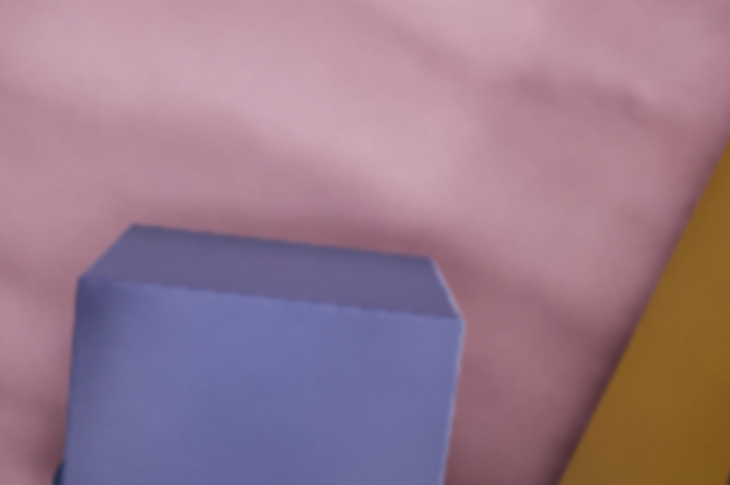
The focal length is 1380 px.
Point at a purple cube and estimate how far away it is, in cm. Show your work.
Position in the image: (330, 439)
Endpoints: (64, 438), (442, 479)
Apparent span = √((442 - 64)² + (479 - 438)²) = 380 px
Actual span ≈ 6.6 cm
Distance from the camera = focal length · actual span / apparent span = 1380 · 6.6 / 380 = 24.0 cm
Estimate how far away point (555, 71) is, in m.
0.288
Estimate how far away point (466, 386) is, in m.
0.313
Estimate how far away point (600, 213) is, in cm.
29.8
